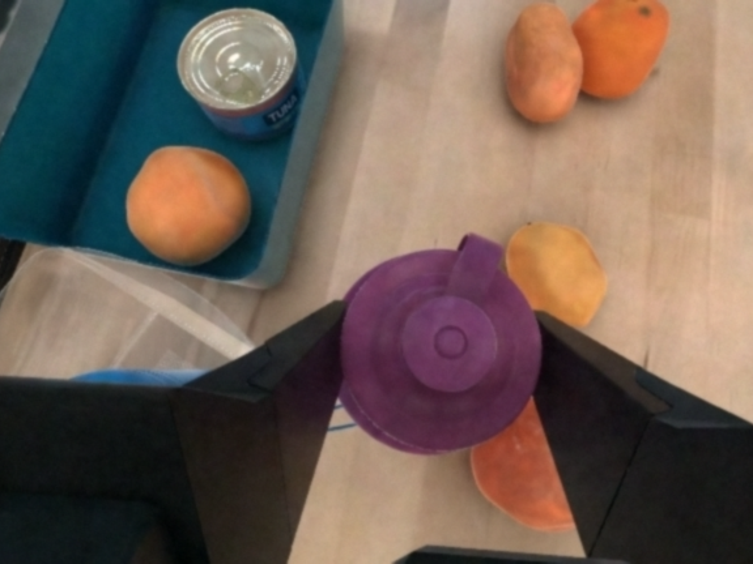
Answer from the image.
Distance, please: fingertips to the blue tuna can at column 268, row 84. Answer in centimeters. 25.7 cm
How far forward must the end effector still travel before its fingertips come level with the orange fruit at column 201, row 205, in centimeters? 13.8 cm
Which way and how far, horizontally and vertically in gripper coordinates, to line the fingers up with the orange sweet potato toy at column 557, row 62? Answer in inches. Right by 3.7 in, up by 3.4 in
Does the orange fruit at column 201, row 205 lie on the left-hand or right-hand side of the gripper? Left
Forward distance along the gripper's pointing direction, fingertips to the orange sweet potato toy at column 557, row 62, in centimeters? 22.5 cm
